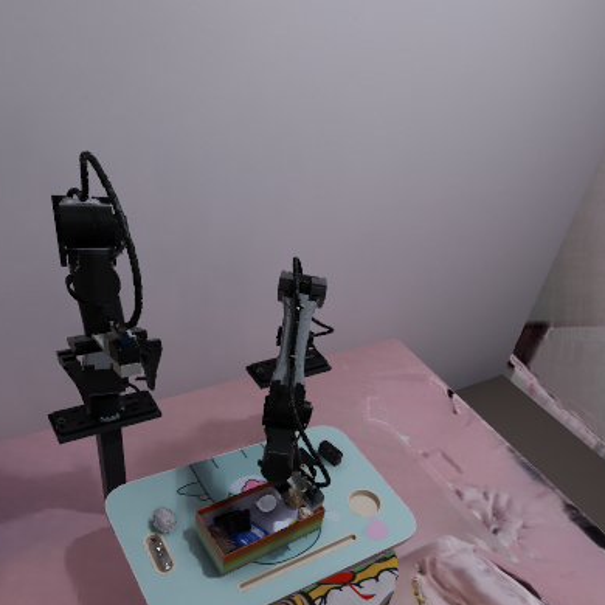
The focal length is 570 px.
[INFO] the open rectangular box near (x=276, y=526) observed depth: 1.2 m.
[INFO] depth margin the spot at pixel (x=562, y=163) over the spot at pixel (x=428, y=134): 0.4 m.
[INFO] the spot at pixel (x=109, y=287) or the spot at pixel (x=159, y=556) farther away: The spot at pixel (x=159, y=556).
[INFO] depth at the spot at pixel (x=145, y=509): 1.2 m.
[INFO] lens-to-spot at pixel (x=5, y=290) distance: 1.4 m.
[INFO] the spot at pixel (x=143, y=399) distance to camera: 1.3 m.
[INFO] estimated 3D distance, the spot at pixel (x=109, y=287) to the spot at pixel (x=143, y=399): 0.6 m.
